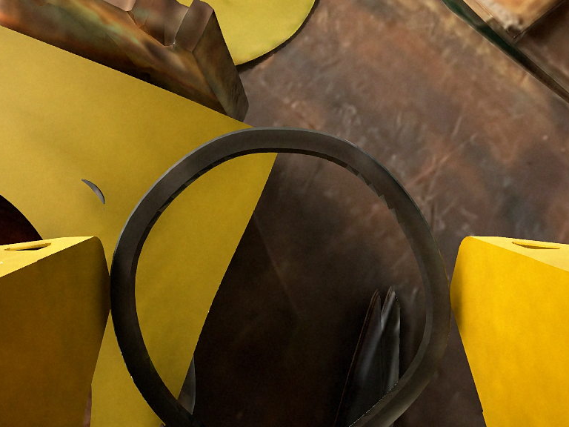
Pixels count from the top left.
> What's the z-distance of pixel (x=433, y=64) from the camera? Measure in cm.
26.0 cm.
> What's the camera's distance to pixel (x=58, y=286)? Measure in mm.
59 mm.
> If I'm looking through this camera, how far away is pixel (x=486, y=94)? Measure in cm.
26.0 cm.
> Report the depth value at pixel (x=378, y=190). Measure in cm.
7.7 cm.
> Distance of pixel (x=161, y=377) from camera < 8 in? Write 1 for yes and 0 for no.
1
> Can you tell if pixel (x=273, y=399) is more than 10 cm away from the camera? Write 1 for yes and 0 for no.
1
